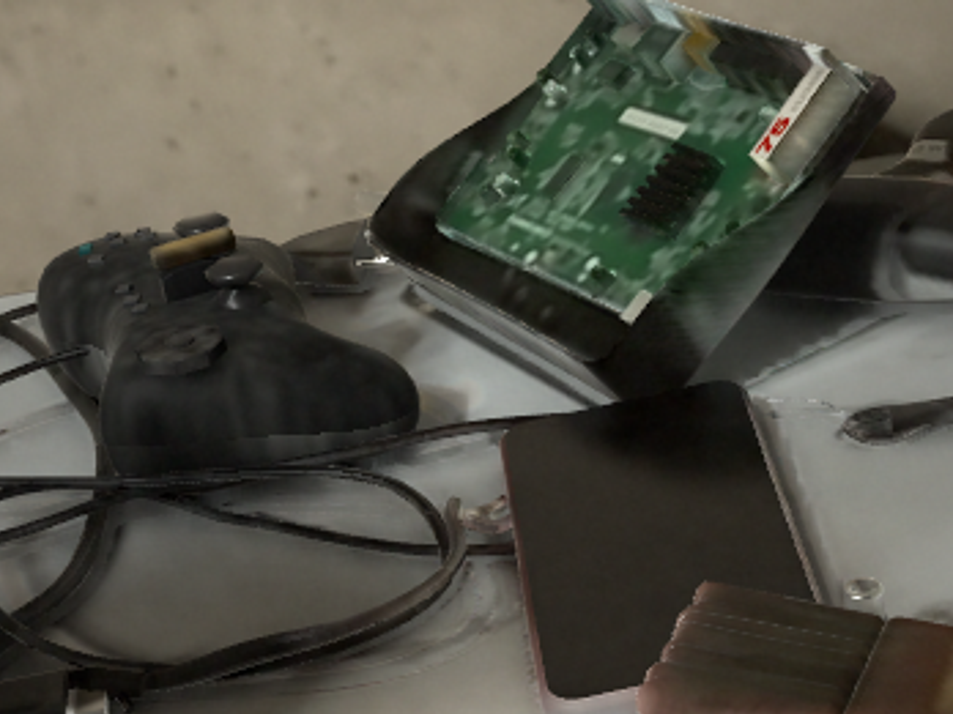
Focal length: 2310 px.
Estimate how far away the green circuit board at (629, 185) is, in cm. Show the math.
Actual span: about 10.6 cm
Endpoints: (560, 284), (743, 24)
Span in pixels = sqrt((743 - 560)^2 + (284 - 24)^2) = 318 px
Depth = focal length * actual span / span in pixels = 2310 * 10.6 / 318 = 77.0 cm
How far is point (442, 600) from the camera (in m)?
0.653
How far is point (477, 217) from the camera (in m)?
0.836
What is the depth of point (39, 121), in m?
0.920
